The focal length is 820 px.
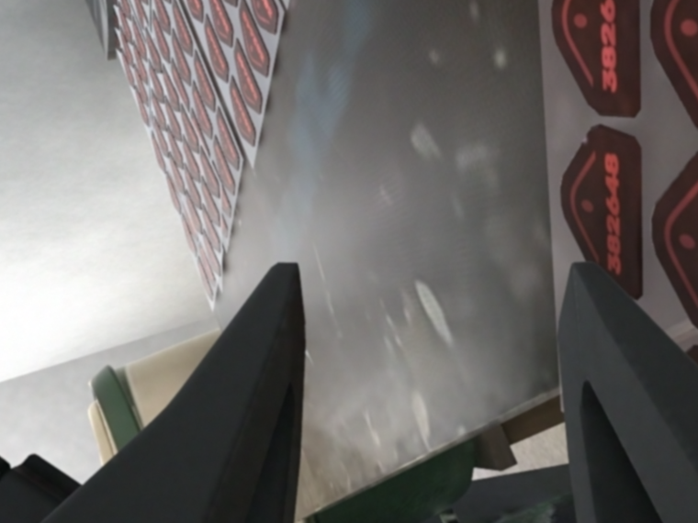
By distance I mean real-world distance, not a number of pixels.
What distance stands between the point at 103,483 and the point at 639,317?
56mm

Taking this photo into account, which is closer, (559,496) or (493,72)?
(493,72)

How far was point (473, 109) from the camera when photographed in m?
0.217

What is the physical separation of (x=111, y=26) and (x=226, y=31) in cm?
34.9

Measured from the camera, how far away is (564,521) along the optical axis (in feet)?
3.488

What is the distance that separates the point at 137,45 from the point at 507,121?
50.2 cm

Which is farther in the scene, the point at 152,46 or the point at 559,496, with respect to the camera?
the point at 559,496

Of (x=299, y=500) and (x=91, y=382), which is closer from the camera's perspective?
(x=299, y=500)

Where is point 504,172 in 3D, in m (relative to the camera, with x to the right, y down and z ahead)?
(0.040, -0.023, 0.211)

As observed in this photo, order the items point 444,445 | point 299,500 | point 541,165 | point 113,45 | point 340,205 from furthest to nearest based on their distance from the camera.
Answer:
point 113,45
point 299,500
point 340,205
point 444,445
point 541,165

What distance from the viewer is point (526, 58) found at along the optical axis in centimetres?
18.8

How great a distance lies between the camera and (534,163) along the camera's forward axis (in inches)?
7.76

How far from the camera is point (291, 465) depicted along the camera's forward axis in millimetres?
99

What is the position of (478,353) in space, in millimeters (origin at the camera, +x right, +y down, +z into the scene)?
(40, 29, 254)

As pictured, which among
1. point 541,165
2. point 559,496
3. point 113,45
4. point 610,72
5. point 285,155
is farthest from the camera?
point 559,496

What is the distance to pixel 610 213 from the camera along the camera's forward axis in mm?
172

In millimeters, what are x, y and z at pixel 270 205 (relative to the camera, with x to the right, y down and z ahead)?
(-41, -29, 428)

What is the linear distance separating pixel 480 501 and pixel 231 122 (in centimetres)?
81.7

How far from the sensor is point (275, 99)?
371 mm

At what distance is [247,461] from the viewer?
7.3 cm

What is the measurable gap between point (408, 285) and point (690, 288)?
14.2cm

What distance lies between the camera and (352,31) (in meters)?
0.274

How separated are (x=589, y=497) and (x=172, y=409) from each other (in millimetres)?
51
